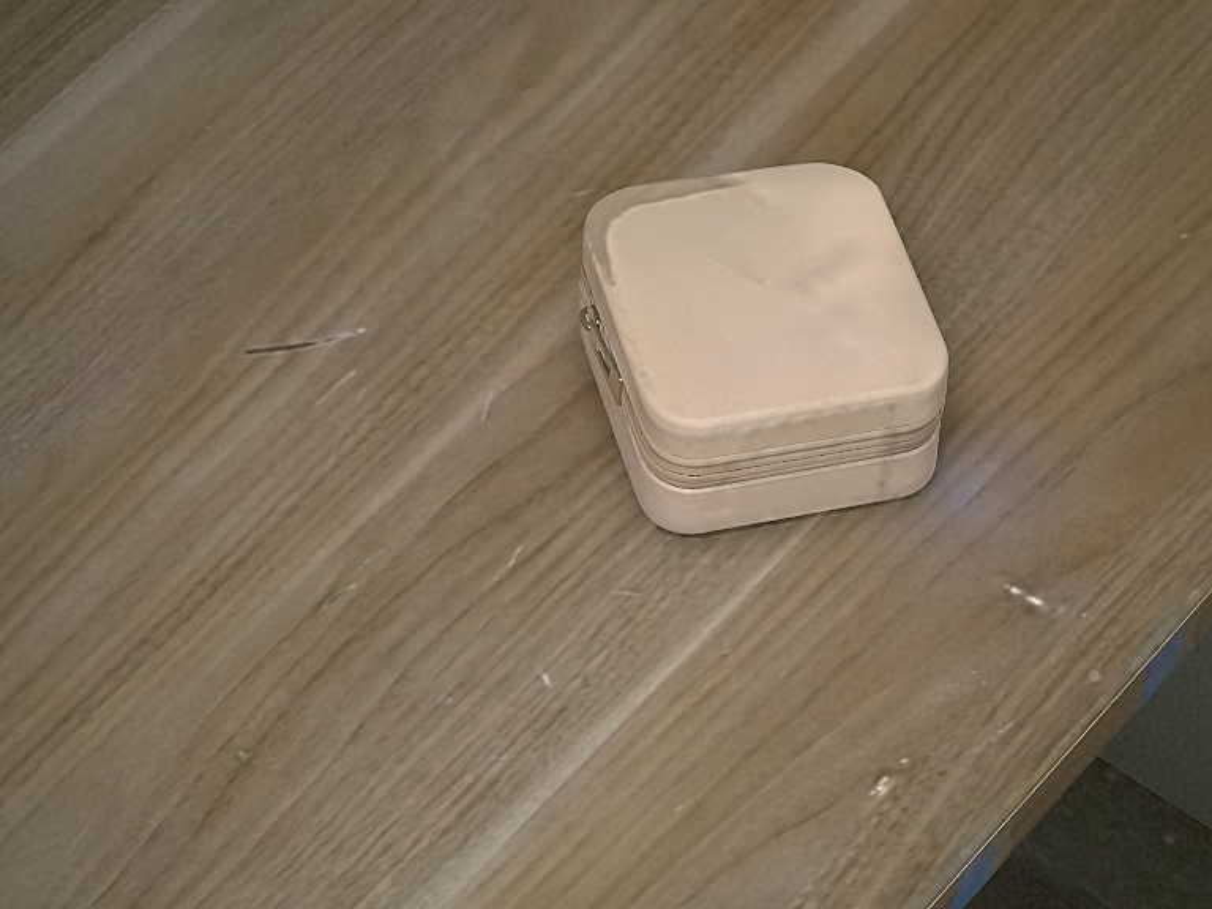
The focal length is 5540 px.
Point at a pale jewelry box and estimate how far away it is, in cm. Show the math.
Location: (718, 400)
Edge pixels: (733, 172), (794, 515)
Size in the image = √((794 − 733)² + (515 − 172)²) = 348 px
Actual size ≈ 11.1 cm
Depth = focal length × actual size / size in the image = 5540 × 11.1 / 348 = 176.7 cm
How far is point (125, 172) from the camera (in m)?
1.763
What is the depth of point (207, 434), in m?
1.697
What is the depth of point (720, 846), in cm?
161.2
